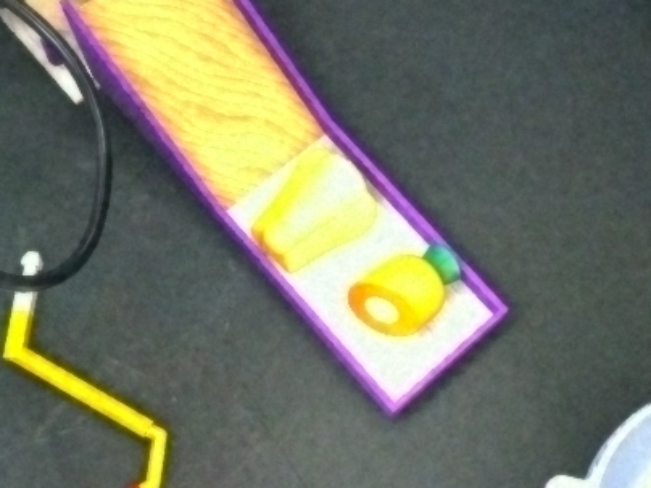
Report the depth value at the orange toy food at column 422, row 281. 483 millimetres
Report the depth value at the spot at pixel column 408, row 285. 481 millimetres
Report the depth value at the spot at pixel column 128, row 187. 537 millimetres
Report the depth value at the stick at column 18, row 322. 507 millimetres
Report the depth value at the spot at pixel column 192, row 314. 517 millimetres
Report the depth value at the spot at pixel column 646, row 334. 515 millimetres
